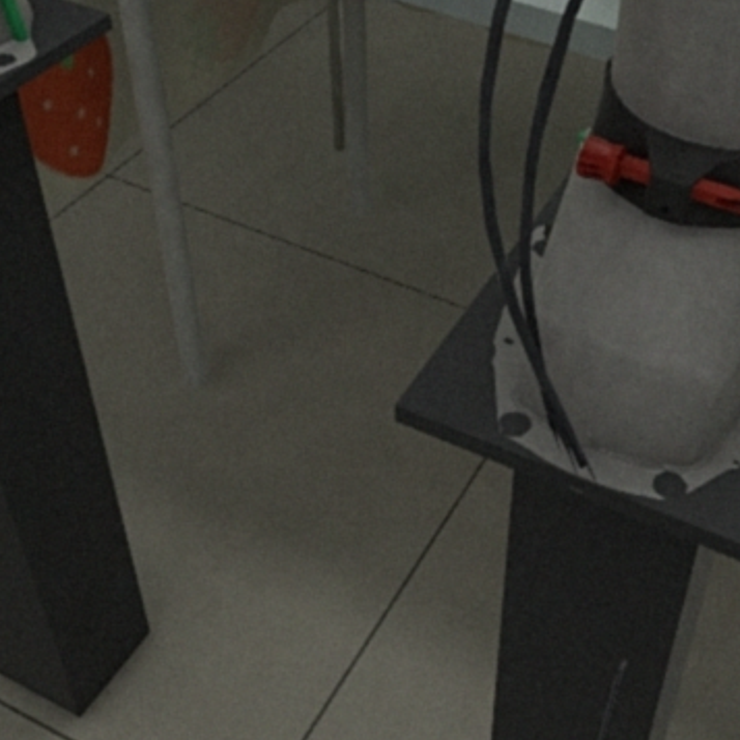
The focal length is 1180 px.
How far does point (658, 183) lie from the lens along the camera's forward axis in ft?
1.678

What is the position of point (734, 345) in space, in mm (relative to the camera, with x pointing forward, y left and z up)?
(522, -166, 11)

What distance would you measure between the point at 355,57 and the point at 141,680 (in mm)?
861

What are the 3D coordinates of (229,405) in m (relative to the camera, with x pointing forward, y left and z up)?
(1.599, 0.181, -0.043)

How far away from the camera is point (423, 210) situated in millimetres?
1876

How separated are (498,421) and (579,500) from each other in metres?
0.109

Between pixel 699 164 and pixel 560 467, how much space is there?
15.5 cm

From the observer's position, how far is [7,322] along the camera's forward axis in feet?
3.143

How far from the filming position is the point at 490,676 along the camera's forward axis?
1.312 m

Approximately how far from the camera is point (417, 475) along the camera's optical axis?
4.940ft

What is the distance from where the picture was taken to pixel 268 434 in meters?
1.562

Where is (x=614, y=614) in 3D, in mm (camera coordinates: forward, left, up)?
(710, -147, -145)

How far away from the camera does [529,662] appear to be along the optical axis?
0.794m

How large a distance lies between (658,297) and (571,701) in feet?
1.222

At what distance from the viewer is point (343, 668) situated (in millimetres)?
1329

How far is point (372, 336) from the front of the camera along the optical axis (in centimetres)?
168.0
